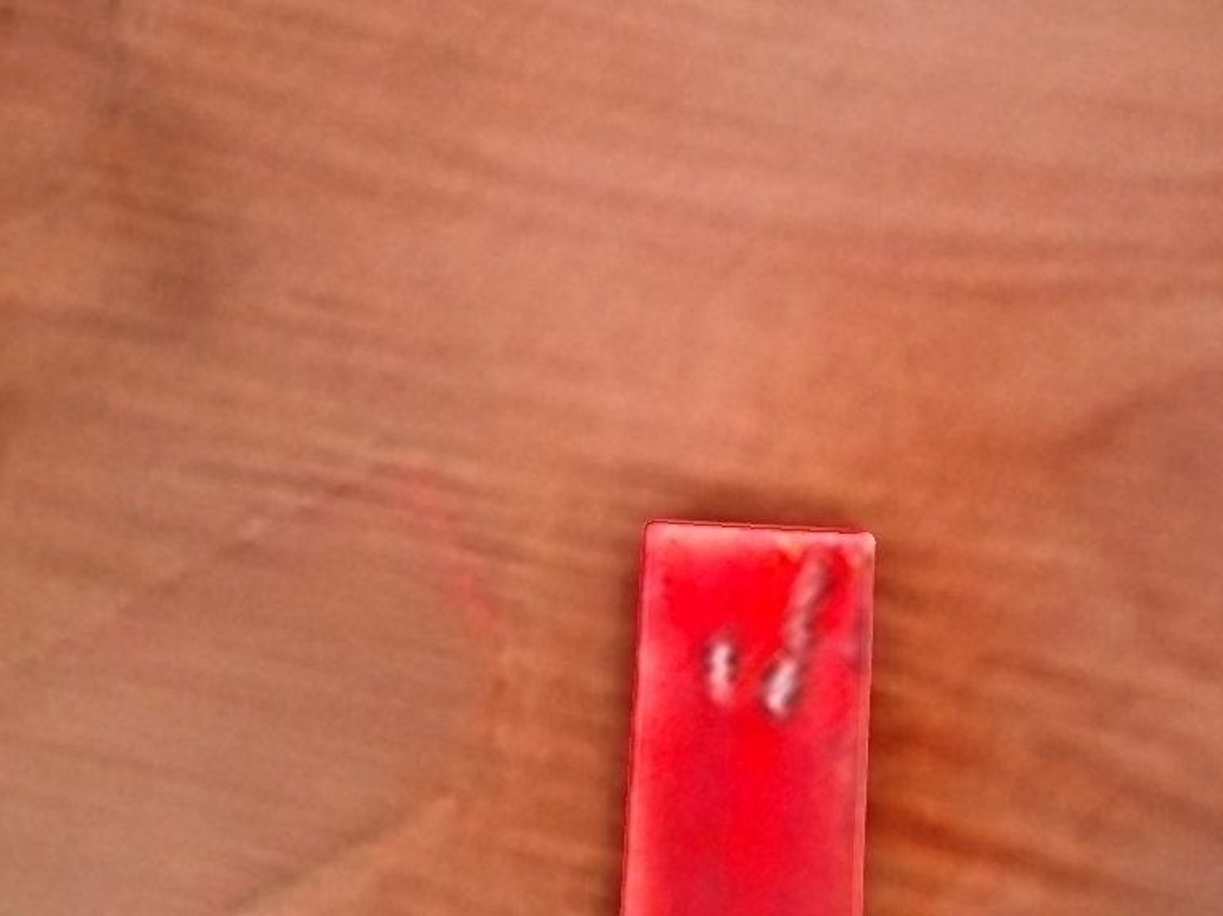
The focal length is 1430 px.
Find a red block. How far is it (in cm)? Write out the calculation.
Pixel: (755, 665)
Edge pixels: (632, 717), (867, 725)
Span in pixels = sqrt((867 - 632)^2 + (725 - 717)^2) = 235 px
Actual span: about 2.7 cm
Distance from the camera = focal length * actual span / span in pixels = 1430 * 2.7 / 235 = 16.4 cm
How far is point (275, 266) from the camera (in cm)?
18.9
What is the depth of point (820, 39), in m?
0.191
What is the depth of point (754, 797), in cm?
16.2
